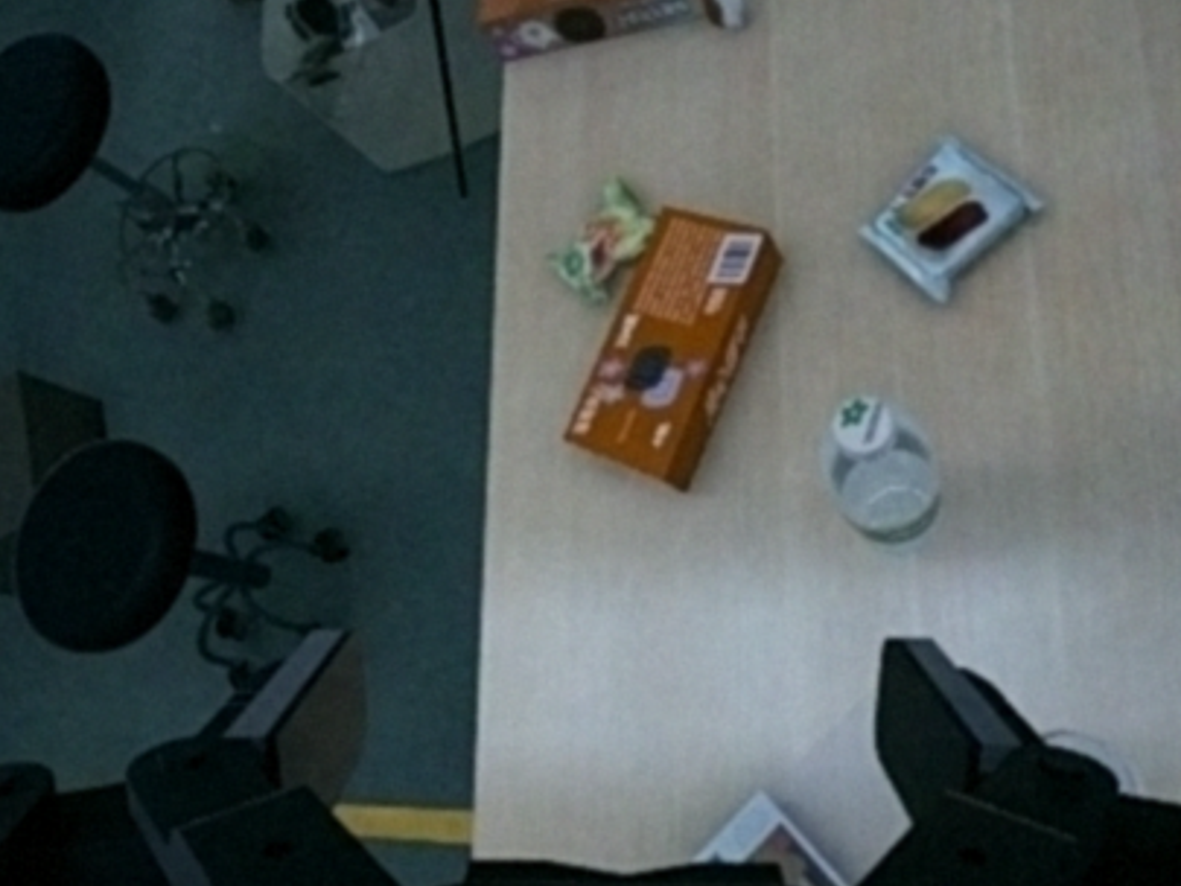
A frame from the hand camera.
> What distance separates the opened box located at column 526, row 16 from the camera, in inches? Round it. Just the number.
32
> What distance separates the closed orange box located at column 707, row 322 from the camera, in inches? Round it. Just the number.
27
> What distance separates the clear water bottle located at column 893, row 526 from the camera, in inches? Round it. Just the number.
21
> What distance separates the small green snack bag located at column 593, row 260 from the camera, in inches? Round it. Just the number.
30
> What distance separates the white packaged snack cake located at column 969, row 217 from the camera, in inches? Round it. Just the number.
26
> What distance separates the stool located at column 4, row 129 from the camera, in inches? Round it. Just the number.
58
